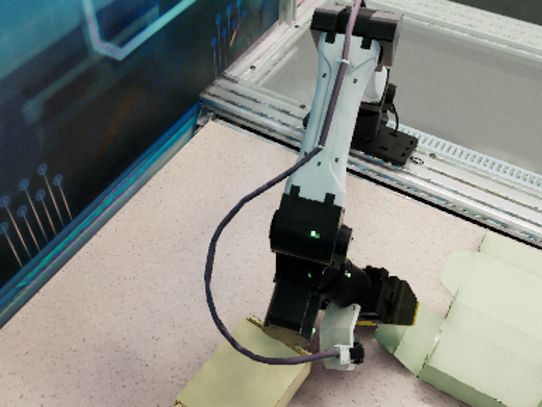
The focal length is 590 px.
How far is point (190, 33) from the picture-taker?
1052mm

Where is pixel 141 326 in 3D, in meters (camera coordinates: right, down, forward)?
(-0.182, 0.171, 0.827)

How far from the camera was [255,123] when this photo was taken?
3.760ft

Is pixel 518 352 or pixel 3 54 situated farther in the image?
pixel 518 352

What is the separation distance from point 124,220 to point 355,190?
0.385m

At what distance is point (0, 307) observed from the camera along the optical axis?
2.915ft

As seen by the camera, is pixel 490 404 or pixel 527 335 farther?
pixel 527 335

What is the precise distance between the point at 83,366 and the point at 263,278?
0.920 ft

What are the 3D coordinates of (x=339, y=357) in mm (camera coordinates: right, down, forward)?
(79, 177, 695)

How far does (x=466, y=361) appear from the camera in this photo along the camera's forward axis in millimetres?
803

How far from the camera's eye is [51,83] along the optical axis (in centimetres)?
79.7

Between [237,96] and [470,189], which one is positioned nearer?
[470,189]

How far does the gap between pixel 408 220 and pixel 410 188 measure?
9.4 centimetres

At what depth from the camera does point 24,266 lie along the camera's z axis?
0.900m

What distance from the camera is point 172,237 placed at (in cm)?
93.1

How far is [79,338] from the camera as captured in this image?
81.1 cm

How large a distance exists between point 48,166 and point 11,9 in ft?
0.803

